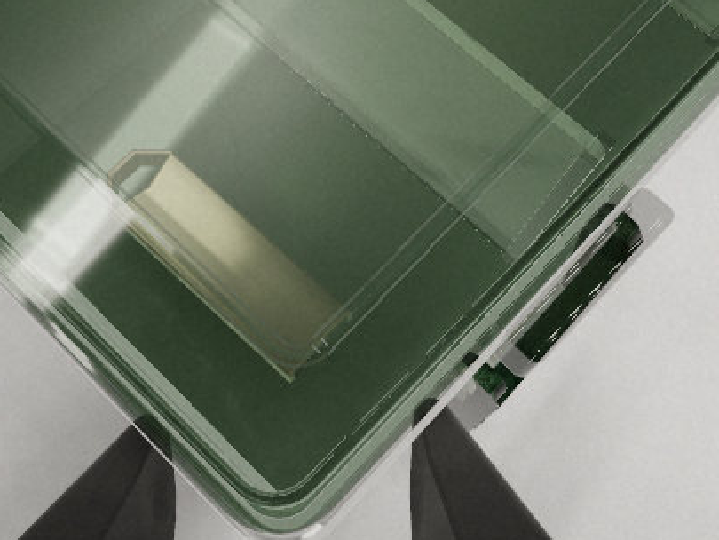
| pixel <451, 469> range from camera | 0.090 meters. |
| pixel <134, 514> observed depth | 0.093 meters. |
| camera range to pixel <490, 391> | 0.108 meters. |
